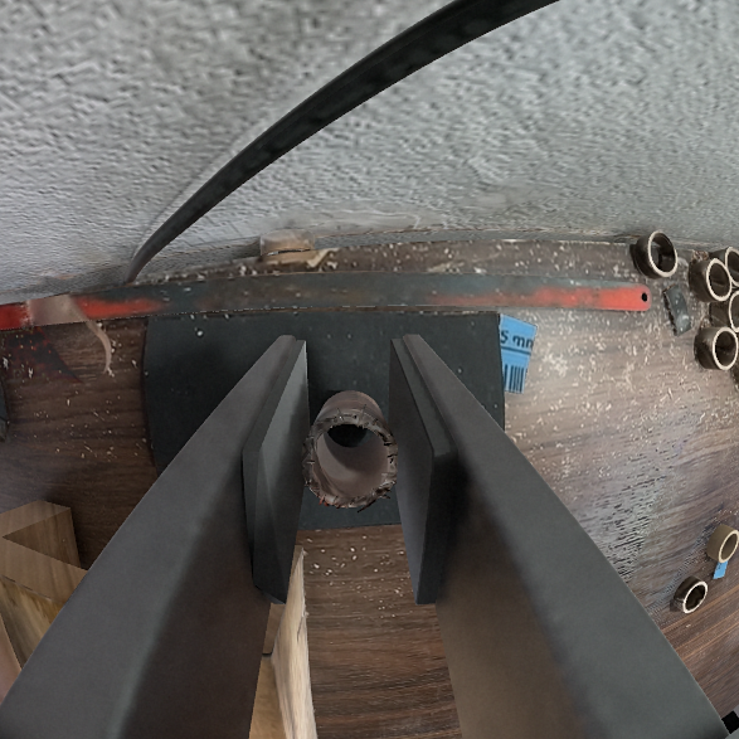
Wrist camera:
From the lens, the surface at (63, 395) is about 13 centimetres away.
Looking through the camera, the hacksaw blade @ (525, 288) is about 14 centimetres away.
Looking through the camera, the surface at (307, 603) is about 14 centimetres away.
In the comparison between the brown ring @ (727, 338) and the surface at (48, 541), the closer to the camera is the surface at (48, 541).
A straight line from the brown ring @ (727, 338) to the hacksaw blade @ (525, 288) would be 12 centimetres long.
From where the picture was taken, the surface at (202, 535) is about 3 centimetres away.
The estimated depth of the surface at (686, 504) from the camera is 15 centimetres.
